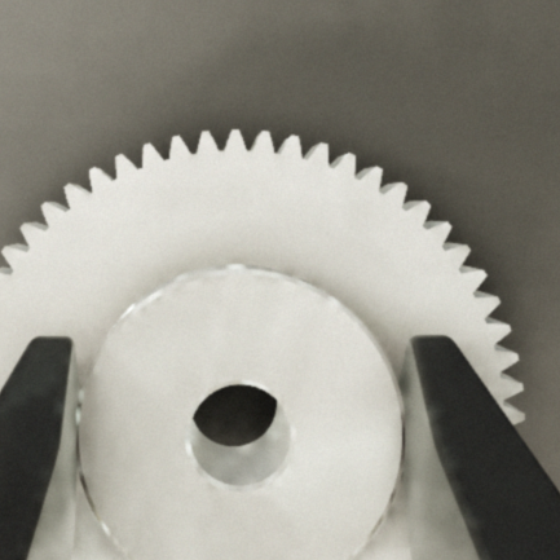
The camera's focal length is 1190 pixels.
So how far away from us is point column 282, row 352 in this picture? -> Around 0.120m.
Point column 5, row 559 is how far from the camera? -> It's roughly 0.095m from the lens.
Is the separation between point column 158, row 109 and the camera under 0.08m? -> no
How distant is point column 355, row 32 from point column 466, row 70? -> Roughly 0.015m in a straight line.
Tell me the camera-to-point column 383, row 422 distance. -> Its depth is about 0.121m.
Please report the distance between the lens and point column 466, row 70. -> About 0.156m from the camera.
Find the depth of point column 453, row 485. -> About 0.104m.
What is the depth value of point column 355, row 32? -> Approximately 0.155m.
